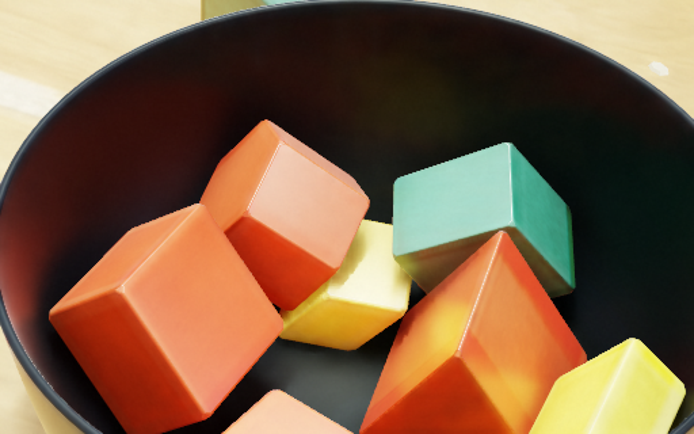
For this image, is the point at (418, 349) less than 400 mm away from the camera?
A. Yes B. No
B
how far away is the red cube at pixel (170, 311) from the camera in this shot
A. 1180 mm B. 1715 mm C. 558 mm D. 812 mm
C
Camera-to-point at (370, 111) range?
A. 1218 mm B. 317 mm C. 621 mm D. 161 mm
C
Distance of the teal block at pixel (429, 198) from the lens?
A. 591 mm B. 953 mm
A
